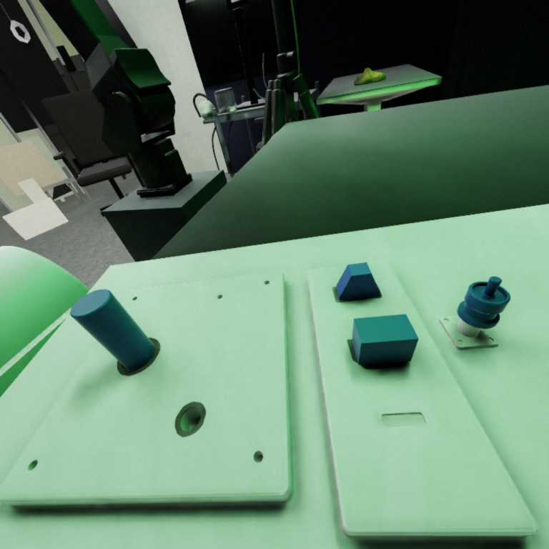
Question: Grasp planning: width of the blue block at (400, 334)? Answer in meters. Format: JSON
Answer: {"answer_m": 0.026}

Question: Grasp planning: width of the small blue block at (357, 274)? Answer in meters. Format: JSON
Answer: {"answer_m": 0.019}

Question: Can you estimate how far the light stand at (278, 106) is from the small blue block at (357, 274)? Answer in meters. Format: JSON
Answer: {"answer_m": 0.632}

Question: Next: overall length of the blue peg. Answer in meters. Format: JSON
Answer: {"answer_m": 0.043}

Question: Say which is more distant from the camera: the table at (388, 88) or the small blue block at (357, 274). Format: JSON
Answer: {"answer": "table"}

